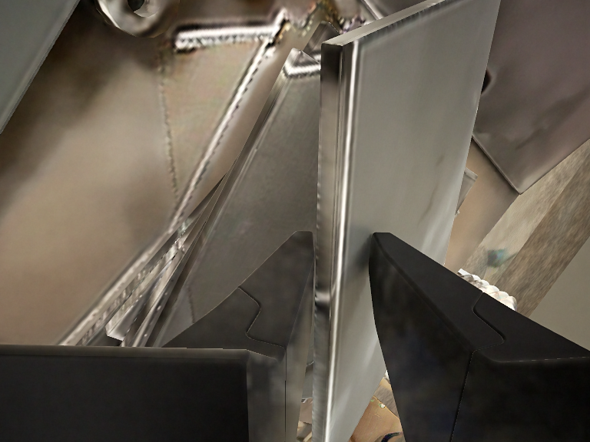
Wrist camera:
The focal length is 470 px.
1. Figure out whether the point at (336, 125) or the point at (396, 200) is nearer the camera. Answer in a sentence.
Comparing how far the point at (396, 200) and the point at (336, 125) are from the camera, the nearer is the point at (336, 125).
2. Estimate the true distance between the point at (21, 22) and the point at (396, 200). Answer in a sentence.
The distance separating the point at (21, 22) and the point at (396, 200) is roughly 90 millimetres.
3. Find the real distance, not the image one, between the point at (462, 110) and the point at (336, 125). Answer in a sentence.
The actual distance between the point at (462, 110) and the point at (336, 125) is close to 100 millimetres.
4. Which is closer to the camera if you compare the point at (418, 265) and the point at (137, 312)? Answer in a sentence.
From the camera's viewpoint, the closer of the point at (418, 265) and the point at (137, 312) is the point at (418, 265).
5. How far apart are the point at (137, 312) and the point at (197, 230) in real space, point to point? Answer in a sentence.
The distance separating the point at (137, 312) and the point at (197, 230) is roughly 32 millimetres.
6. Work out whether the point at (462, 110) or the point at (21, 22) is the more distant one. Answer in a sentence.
Between the point at (462, 110) and the point at (21, 22), the object deeper in the scene is the point at (462, 110).
